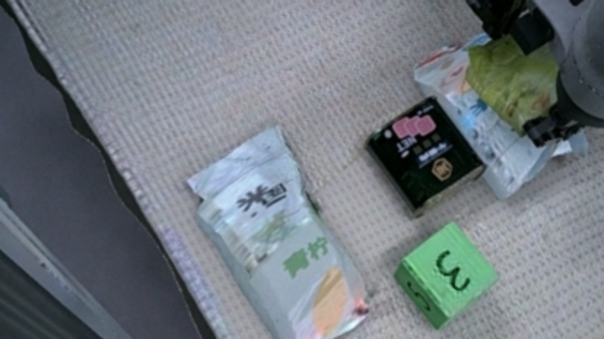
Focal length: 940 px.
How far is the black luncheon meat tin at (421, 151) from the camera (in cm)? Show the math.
Real size ≈ 10.1 cm
Edges: (397, 117), (453, 195)
Size in the image = √((453 − 397)² + (195 − 117)²) = 96 px
Depth = focal length × real size / size in the image = 940 × 10.1 / 96 = 98.9 cm
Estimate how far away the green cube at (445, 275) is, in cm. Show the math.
Real size ≈ 7.5 cm
Edges: (420, 244), (469, 305)
Size in the image = √((469 − 420)² + (305 − 244)²) = 78 px
Depth = focal length × real size / size in the image = 940 × 7.5 / 78 = 90.4 cm
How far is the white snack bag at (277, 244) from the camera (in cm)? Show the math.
Real size ≈ 21.6 cm
Edges: (227, 155), (330, 338)
Size in the image = √((330 − 227)² + (338 − 155)²) = 210 px
Depth = focal length × real size / size in the image = 940 × 21.6 / 210 = 96.7 cm
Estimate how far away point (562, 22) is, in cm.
73.8
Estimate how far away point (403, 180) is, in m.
0.95
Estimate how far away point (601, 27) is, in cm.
64.5
